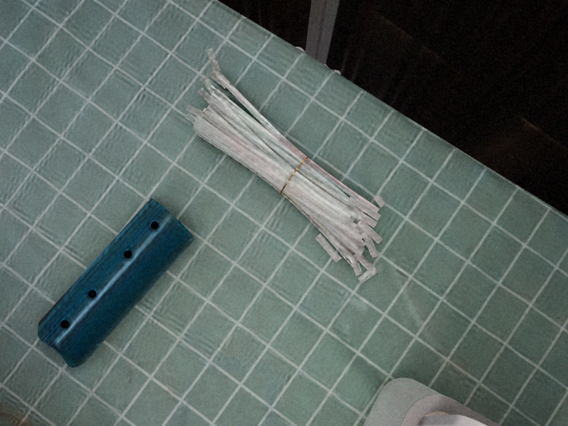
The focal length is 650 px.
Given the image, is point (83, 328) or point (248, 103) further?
point (248, 103)

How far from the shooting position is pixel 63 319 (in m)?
0.631

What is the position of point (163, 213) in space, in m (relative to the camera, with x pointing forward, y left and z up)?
(0.644, 0.121, 0.000)

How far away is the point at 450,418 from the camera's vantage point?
17.04 inches

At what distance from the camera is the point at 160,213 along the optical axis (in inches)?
25.37

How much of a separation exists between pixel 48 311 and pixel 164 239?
13.7 centimetres

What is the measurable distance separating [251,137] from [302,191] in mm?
76

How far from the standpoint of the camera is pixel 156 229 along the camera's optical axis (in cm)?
64.2

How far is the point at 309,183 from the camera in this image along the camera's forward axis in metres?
0.650

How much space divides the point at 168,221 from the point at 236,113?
131mm

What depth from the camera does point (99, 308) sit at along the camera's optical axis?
2.077ft

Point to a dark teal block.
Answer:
(105,292)

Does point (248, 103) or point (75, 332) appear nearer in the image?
point (75, 332)

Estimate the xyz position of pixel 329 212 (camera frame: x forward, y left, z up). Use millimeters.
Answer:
(645, -45, 0)

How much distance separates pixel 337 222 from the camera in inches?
25.47

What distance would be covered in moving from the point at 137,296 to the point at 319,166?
0.744ft

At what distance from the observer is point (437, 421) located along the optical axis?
1.498ft
